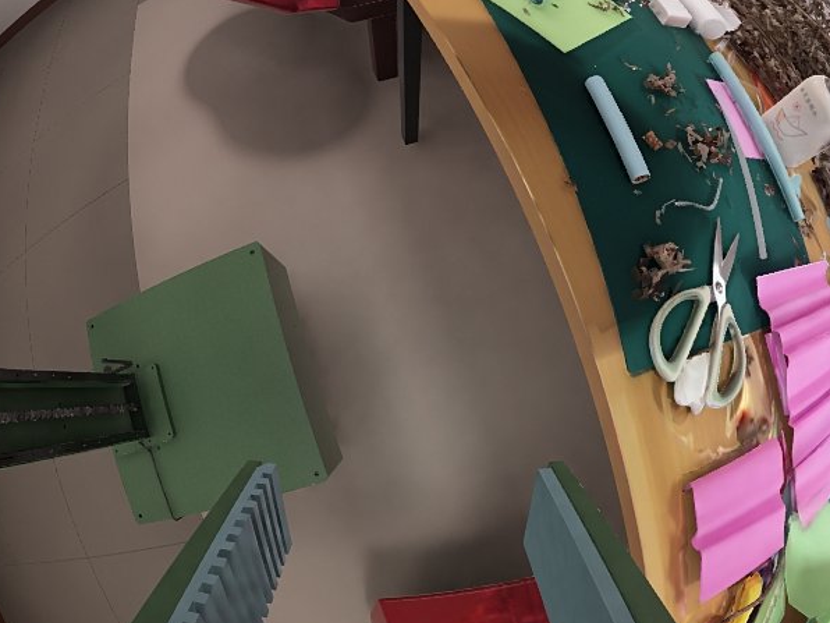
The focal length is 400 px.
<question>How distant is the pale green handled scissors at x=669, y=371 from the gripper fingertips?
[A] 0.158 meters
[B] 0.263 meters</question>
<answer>B</answer>
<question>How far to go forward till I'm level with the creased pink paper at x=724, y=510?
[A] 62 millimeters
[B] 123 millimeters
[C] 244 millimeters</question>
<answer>B</answer>
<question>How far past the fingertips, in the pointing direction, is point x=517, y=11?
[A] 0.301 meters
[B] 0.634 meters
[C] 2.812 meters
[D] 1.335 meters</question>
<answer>A</answer>
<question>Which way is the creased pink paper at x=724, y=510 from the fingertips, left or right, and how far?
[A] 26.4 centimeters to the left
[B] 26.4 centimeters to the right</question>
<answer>B</answer>
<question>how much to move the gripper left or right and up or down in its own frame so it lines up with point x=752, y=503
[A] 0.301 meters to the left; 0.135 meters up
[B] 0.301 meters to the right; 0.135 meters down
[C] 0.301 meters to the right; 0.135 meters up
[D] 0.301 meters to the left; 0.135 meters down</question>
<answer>B</answer>
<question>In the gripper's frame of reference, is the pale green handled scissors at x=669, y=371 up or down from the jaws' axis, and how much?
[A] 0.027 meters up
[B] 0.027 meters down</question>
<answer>B</answer>
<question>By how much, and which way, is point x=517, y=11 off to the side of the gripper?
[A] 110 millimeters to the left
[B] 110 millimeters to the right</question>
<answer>B</answer>
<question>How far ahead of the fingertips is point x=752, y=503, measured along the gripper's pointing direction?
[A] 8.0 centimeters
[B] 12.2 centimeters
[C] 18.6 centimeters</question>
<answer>B</answer>
